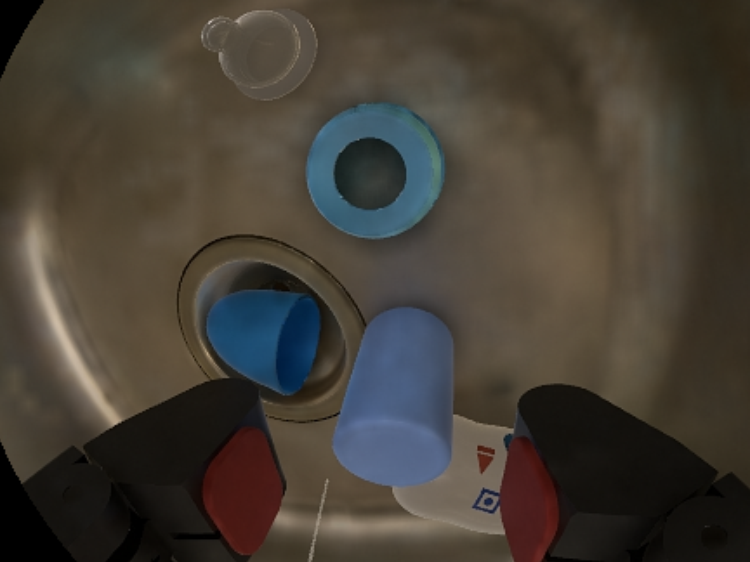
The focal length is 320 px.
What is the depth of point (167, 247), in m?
0.127
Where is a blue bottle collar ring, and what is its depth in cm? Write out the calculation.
Position in the image: (426, 182)
Edges: (326, 218), (423, 121)
Size in pixels = sqrt((423 - 326)^2 + (218 - 121)^2) = 137 px
Actual size: about 4.5 cm
Distance = focal length * actual size / size in pixels = 320 * 4.5 / 137 = 10.5 cm
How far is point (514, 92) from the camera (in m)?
0.104
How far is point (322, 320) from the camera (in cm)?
17.8
